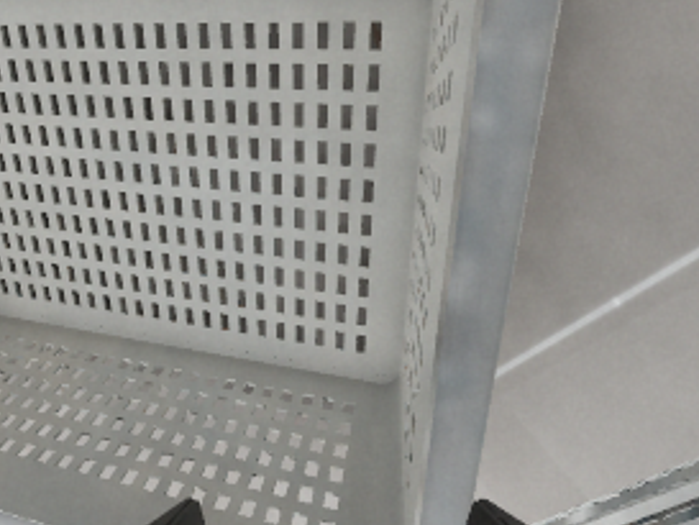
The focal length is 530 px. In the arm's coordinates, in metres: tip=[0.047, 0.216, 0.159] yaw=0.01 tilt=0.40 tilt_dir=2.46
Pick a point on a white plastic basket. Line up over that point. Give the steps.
White plastic basket: at (446, 282)
Going straight down, the gripper lands at: (412, 328)
Offset right in the picture ≈ 0.016 m
Offset up in the picture ≈ 0.044 m
Picture right, in the arm's axes = (cos(yaw), sin(yaw)) = (cos(0.01), sin(0.01)) = (1.000, 0.010)
Picture up, in the arm's axes = (-sin(yaw), cos(yaw)) = (-0.010, 1.000)
Move = offset right × picture right + offset up × picture up = 0.016 × (1.000, 0.010) + 0.044 × (-0.010, 1.000) = (0.016, 0.044) m
Target = tip + move = (0.047, 0.216) + (0.016, 0.044) = (0.063, 0.260) m
Distance to move = √(0.016² + 0.044²) = 0.047 m
Lined up before moving (within 0.02 m)? 0.047 ≥ 0.02, so no
